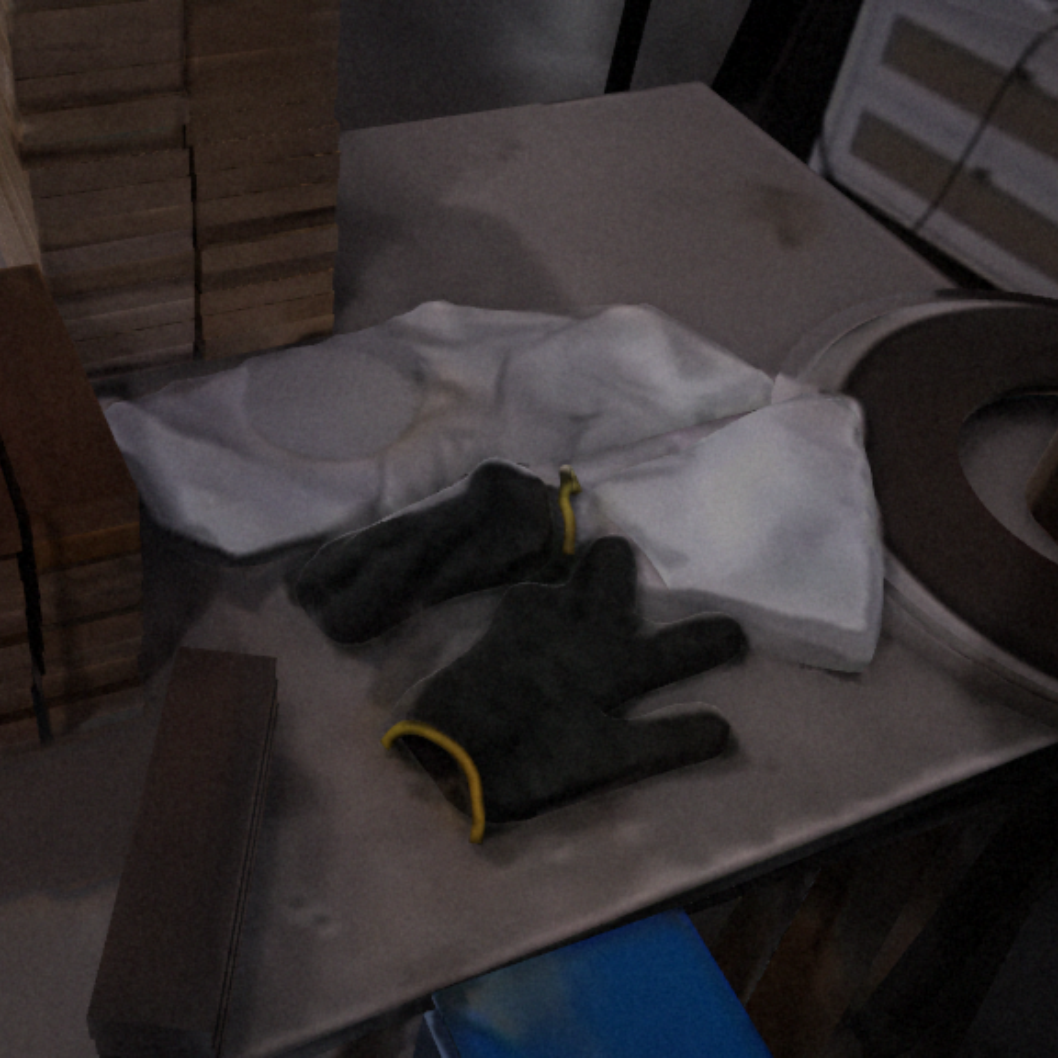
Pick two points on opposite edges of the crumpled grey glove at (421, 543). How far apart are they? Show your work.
Real size: about 5.8 cm
Opposite edges: (403, 509), (450, 598)
Size in the image = sqrt((450 - 403)^2 + (598 - 509)^2) = 101 px
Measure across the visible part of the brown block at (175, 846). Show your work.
Real size: about 4.6 cm
Opposite edges: (130, 839), (243, 858)
Size in the image = sqrt((243 - 130)^2 + (858 - 839)^2) = 115 px
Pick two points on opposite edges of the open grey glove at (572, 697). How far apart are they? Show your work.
Real size: about 12.1 cm
Opposite edges: (495, 610), (644, 778)
Size in the image = sqrt((644 - 495)^2 + (778 - 610)^2) = 225 px
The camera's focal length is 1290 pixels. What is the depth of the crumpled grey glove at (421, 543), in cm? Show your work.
Depth = focal length * real size / size in the image = 1290 * 5.8 / 101 = 74.1 cm
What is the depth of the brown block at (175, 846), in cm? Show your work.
Depth = focal length * real size / size in the image = 1290 * 4.6 / 115 = 51.6 cm
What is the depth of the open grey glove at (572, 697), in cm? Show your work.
Depth = focal length * real size / size in the image = 1290 * 12.1 / 225 = 69.4 cm
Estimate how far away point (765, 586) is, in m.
0.725
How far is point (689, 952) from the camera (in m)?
0.448
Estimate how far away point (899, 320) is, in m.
0.902
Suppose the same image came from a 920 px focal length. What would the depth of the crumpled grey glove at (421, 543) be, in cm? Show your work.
Depth = focal length * real size / size in the image = 920 * 5.8 / 101 = 52.8 cm
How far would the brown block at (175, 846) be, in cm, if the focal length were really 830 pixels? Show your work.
Depth = focal length * real size / size in the image = 830 * 4.6 / 115 = 33.2 cm
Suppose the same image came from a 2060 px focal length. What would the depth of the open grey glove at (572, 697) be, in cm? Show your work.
Depth = focal length * real size / size in the image = 2060 * 12.1 / 225 = 110.8 cm
